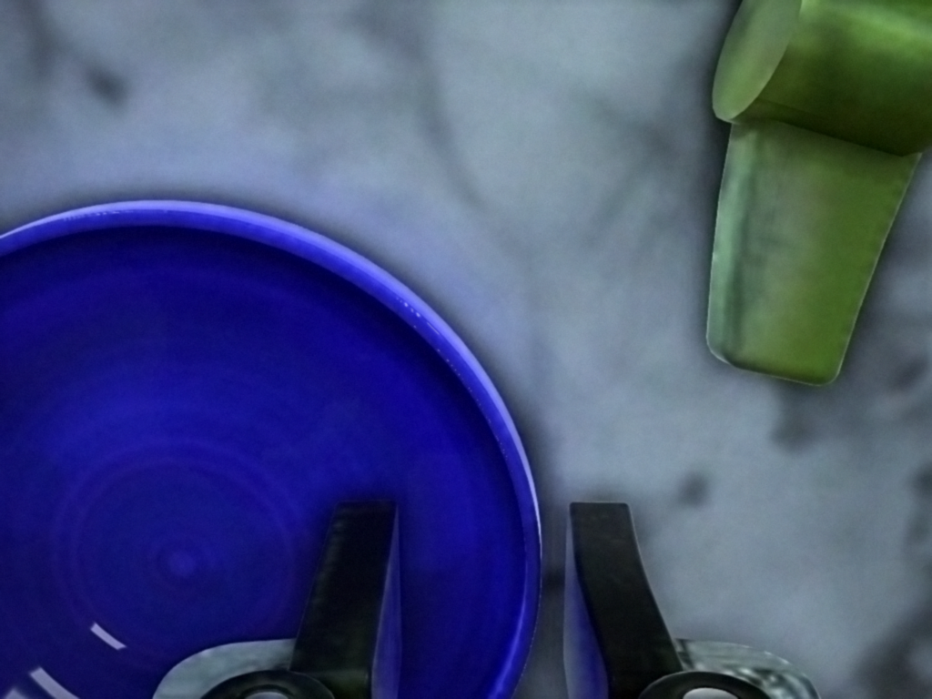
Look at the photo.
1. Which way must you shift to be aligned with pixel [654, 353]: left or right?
Right
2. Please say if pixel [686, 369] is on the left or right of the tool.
Right
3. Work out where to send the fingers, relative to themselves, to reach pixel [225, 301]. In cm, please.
Left 2.9 centimeters; up 3.2 centimeters; forward 0.6 centimeters
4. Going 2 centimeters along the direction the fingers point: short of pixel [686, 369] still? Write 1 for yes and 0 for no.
0
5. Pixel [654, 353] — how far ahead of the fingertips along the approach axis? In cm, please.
0.8 centimeters
